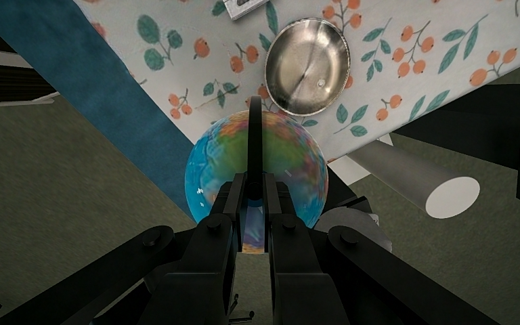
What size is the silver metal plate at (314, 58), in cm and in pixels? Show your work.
Physical span ~ 14.3 cm
Edge pixels: (269, 47), (345, 85)
Span in the image = sqrt((345 - 269)**2 + (85 - 47)**2) = 85 px
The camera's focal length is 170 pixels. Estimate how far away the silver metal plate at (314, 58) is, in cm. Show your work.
Distance = focal length * physical span / span in the image = 170 * 14.3 / 85 = 28.6 cm
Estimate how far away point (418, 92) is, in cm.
30.7
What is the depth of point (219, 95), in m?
0.301
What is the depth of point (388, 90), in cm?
30.4
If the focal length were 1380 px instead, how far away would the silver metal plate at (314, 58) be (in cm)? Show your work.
Distance = focal length * physical span / span in the image = 1380 * 14.3 / 85 = 232.2 cm
